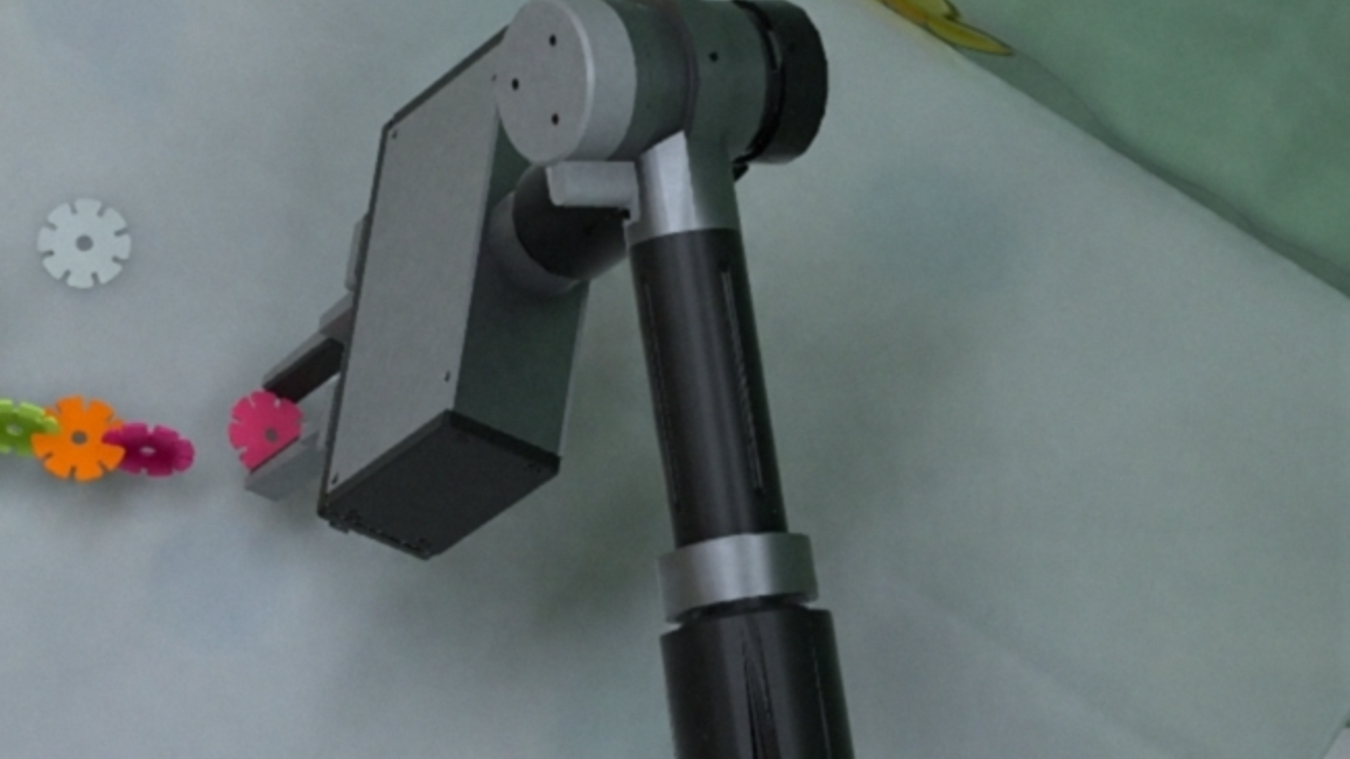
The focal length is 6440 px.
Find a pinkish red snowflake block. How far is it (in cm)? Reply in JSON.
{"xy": [249, 436], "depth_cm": 220.1}
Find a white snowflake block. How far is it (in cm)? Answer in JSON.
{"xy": [90, 218], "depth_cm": 226.7}
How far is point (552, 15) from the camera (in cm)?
192.1
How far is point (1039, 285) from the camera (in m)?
2.282
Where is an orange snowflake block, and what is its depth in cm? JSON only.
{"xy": [90, 461], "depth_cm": 219.9}
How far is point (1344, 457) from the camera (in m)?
2.272
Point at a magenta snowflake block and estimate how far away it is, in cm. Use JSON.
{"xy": [164, 446], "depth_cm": 220.1}
